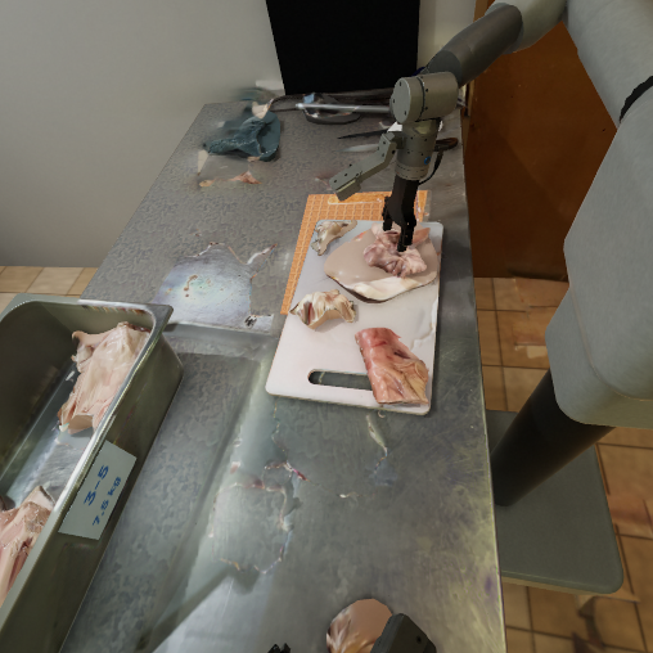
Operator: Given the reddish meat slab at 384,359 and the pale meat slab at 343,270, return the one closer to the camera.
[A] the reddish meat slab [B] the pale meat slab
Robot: [A]
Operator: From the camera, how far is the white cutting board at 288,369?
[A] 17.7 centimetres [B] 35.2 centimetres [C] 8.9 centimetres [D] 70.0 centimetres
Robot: [D]
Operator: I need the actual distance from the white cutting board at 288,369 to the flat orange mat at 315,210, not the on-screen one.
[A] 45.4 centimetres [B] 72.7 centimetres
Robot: [A]
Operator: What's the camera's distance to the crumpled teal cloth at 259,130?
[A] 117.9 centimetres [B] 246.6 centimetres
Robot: [A]
